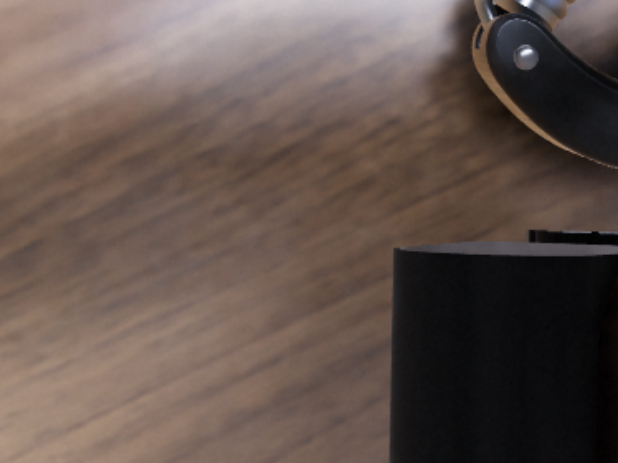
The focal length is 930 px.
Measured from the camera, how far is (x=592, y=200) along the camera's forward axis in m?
0.164

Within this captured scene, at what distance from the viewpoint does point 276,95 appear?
0.527 ft

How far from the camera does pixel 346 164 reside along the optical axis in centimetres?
16.3

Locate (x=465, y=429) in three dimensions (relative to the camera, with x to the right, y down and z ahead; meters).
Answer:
(0.008, 0.010, 0.046)

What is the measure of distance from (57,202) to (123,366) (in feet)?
0.103

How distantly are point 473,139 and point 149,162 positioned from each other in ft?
0.187

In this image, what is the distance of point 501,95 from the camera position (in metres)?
0.150

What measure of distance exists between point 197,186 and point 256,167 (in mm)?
11

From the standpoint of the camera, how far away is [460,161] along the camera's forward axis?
163 millimetres

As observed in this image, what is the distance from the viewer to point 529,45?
14.2cm

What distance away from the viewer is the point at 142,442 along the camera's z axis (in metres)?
0.171

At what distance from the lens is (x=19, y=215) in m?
0.164

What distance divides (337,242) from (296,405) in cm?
3.1

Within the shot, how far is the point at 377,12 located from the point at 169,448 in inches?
3.39

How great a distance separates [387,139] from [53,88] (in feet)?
0.192

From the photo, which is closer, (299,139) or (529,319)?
(529,319)

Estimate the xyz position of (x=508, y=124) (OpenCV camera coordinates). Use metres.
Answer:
(0.035, -0.019, 0.162)

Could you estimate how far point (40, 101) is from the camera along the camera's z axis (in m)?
0.160

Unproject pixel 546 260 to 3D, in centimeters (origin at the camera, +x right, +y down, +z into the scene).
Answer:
(1.2, 0.1, 4.6)
